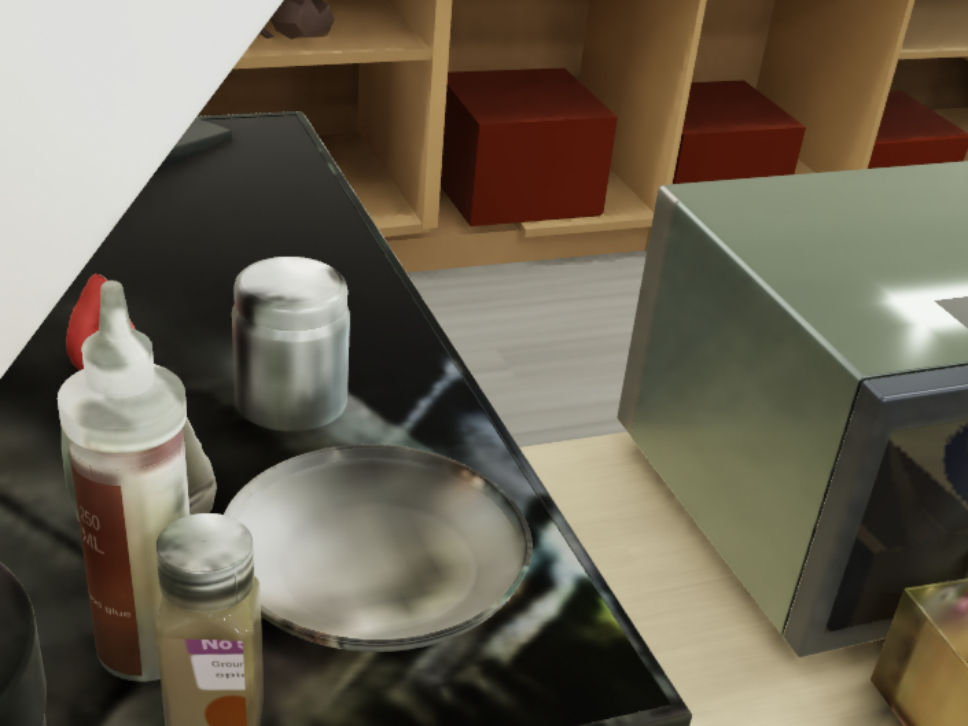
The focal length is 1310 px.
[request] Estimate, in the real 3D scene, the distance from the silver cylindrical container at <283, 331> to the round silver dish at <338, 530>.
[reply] roughly 11.2cm
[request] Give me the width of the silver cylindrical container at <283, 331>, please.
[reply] roughly 5.9cm
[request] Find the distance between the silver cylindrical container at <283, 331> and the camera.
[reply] roughly 65.7cm
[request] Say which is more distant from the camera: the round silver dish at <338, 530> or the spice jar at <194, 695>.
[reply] the round silver dish
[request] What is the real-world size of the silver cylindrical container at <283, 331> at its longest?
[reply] roughly 9.2cm
